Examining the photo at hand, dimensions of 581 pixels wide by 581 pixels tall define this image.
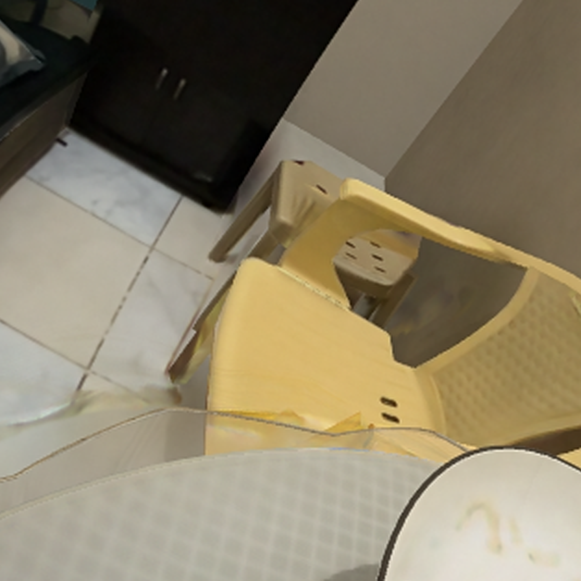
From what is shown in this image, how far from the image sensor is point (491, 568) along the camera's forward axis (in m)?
0.194

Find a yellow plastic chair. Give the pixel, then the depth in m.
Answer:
[543, 330], 0.868 m

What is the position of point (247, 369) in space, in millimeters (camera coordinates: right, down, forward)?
(-64, 115, 791)

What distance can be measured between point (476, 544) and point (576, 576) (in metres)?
0.067

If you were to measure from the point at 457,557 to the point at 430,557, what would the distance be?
17 mm

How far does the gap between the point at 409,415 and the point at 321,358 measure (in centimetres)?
18.3

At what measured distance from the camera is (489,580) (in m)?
0.189

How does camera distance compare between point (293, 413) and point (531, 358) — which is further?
point (531, 358)

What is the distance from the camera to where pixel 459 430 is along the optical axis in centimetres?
86.9

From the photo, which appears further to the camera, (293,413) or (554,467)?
(293,413)

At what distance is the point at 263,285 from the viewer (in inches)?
36.99

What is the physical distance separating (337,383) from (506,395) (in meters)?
0.292

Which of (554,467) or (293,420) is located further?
(293,420)

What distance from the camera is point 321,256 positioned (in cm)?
99.2

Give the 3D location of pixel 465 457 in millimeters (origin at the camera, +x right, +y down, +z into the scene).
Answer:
(66, 65, 195)

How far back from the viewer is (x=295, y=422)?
76.5 centimetres

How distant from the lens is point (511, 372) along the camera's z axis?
88.5 cm

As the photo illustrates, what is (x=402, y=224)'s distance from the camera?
91.9cm
